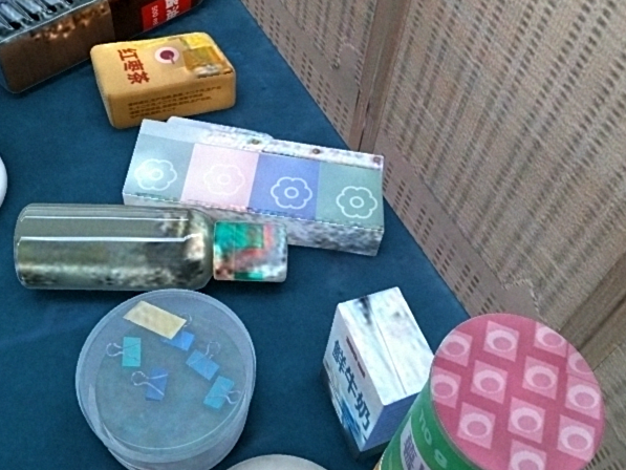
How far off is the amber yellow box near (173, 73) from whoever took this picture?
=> 575 mm
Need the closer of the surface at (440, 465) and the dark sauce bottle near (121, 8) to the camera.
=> the surface at (440, 465)
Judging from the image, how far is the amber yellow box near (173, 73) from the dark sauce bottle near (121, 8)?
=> 93 mm
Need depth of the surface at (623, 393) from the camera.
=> 780 mm
